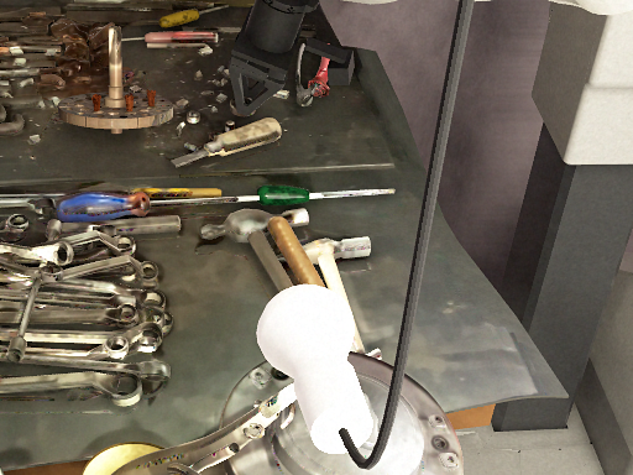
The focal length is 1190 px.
Q1. Estimate how far from the lens the green screwdriver @ (275, 196) is. Tell me briefly.
A1. I'd say 1.33 m.

Q2. Could you estimate how far the round perforated disc @ (116, 110) is from the camera? Tell me briefly.
A2. Its depth is about 1.38 m.

Q3. Checking: how far is the small hammer @ (287, 243) from the round perforated disc @ (116, 110)? Tell me briefly.
A3. About 0.29 m, straight-line.

Q4. Say the depth of the small hammer @ (287, 243). Tell me briefly.
A4. About 1.24 m from the camera.

Q5. How far back from the lens is the point at (246, 105)? Tell me briefly.
A5. Depth: 1.40 m.

Q6. I'd like the distance from the camera to the point at (354, 301). Tell me briefly.
A6. Somewhere near 1.24 m.

Q7. Which has the lower depth value, the point at (596, 424) or the point at (8, 38)? Tell me briefly.
A7. The point at (8, 38) sits closer.

